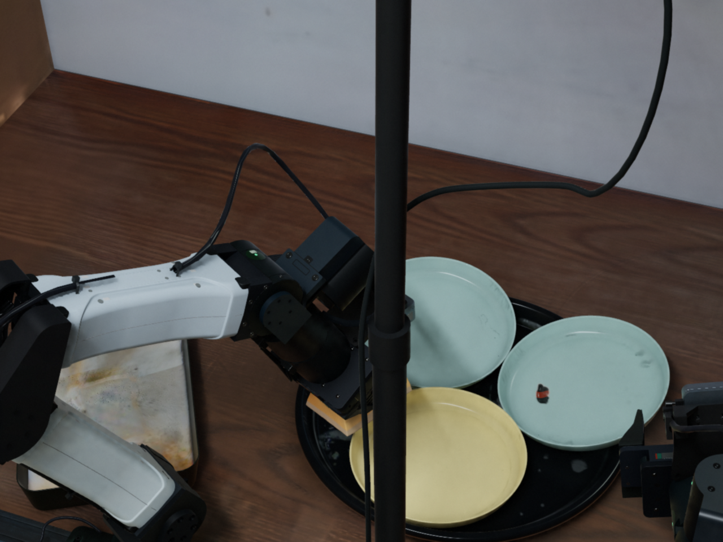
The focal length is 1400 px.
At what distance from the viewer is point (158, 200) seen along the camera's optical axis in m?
1.82

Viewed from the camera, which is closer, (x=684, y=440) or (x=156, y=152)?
(x=684, y=440)

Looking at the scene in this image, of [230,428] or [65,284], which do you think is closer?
[65,284]

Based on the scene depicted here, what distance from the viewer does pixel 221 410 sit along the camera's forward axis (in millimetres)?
1544

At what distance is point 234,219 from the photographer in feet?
5.86

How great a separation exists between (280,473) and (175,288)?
1.360 feet

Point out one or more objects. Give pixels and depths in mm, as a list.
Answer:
- mint green plate (557, 366): 1559 mm

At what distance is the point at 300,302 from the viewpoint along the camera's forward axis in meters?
1.21

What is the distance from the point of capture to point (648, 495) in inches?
48.35

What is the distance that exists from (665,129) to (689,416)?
2.114ft

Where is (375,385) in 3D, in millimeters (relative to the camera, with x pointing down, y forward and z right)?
(83, 1011, 10)

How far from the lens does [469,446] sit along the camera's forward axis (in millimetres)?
1490

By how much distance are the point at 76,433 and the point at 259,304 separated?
0.18 m

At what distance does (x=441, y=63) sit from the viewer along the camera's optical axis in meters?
1.79

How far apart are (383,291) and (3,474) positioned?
0.69m

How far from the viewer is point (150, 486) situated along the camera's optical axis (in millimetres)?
1218

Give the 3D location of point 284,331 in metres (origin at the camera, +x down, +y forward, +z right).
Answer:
(0.052, 1.206, -0.066)
